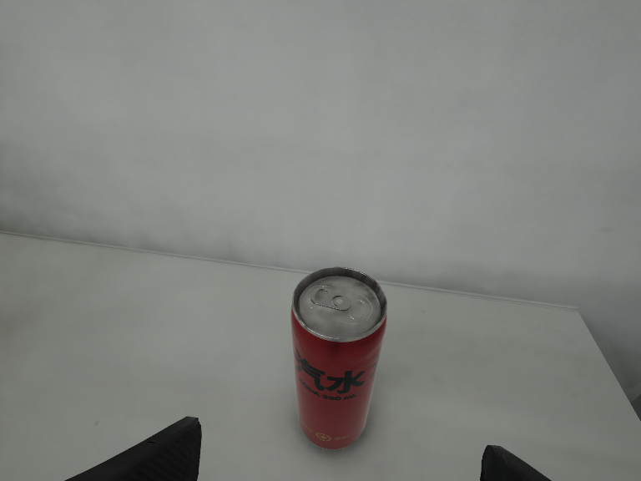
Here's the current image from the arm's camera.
Need to know if the surface at (519,450) is further from the camera than the red soda can at (352,323). Return a boolean.
Answer:
true
What is the true 3D distance from the red soda can at (352,323) to the surface at (266,3)? [cm] Just the number.
Answer:
24.6
What's the z-distance of the surface at (355,309) from the camera? [cm] Just the number.
Answer:
18.5
camera to the surface at (36,161) distance pls
[cm] Just the number.
Answer:
38.6
